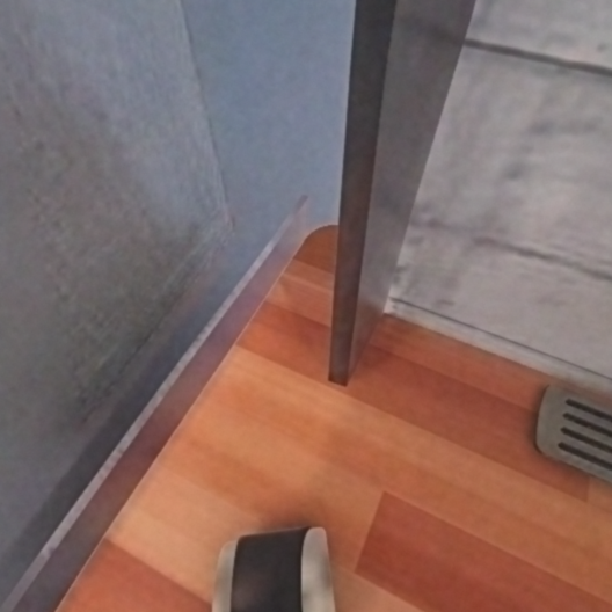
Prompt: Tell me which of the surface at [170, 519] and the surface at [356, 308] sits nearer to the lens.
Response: surface at [356, 308]

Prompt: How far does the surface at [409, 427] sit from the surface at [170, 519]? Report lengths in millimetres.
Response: 101

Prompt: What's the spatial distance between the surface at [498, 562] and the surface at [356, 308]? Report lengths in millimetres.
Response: 107

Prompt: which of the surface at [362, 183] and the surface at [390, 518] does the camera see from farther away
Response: surface at [390, 518]

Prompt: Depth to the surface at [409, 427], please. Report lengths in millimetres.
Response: 159

